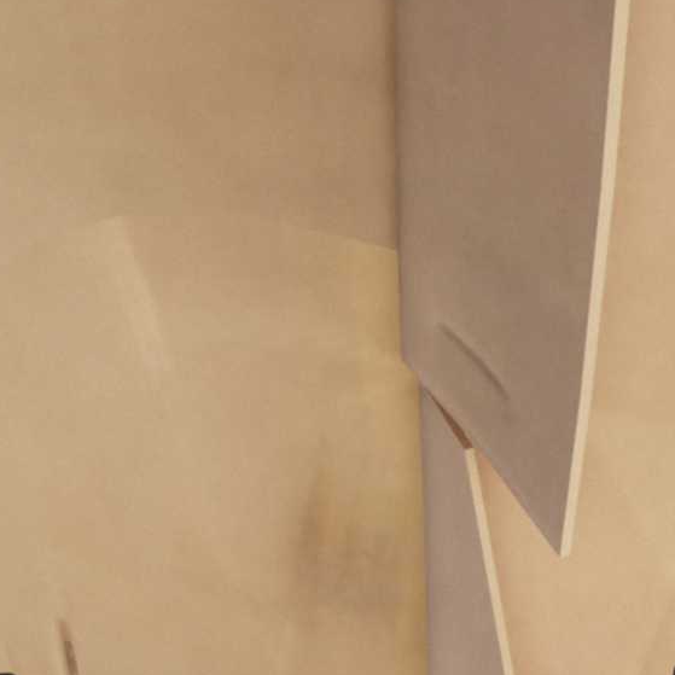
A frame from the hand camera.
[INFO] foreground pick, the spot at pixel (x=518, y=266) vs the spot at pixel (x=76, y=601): spot at pixel (x=518, y=266)
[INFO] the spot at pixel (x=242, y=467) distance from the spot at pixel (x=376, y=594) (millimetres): 46
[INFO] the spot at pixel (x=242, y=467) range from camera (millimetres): 241
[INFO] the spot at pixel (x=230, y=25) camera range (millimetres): 179
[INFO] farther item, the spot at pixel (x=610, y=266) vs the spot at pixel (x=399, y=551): spot at pixel (x=399, y=551)
